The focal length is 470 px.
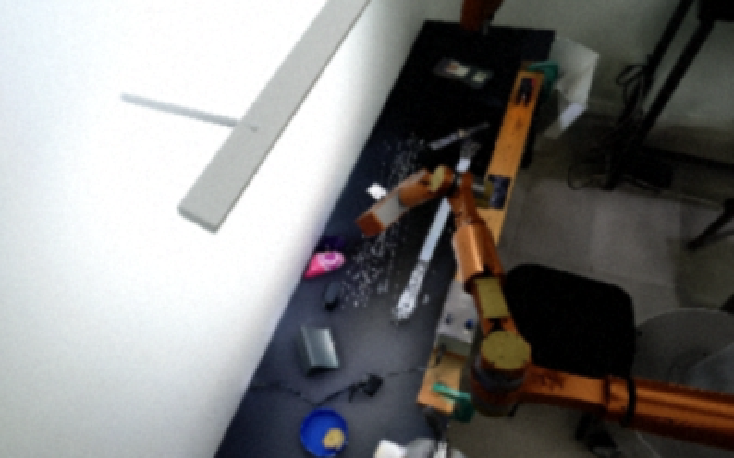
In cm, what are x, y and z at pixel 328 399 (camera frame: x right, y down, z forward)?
(-8.1, 34.4, 90.5)

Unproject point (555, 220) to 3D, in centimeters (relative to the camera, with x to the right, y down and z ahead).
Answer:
(79.7, -2.2, 217.6)

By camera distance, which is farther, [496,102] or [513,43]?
[513,43]

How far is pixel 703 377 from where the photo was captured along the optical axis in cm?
130.3

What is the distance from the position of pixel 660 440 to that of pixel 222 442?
1.151 metres

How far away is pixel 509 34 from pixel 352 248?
927 millimetres

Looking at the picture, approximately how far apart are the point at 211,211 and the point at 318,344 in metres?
0.625

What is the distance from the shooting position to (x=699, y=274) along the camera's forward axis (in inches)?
78.32

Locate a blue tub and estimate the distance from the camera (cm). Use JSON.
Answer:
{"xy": [320, 427], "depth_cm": 87.6}

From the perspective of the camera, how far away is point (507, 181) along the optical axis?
117.8cm

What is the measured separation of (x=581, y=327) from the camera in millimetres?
1380

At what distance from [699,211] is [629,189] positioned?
269 mm

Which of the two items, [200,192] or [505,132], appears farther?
[505,132]

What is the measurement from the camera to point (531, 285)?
57.84 inches

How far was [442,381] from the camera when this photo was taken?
90.7 cm

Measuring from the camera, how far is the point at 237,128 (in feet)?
1.421

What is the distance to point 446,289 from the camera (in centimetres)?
106.1
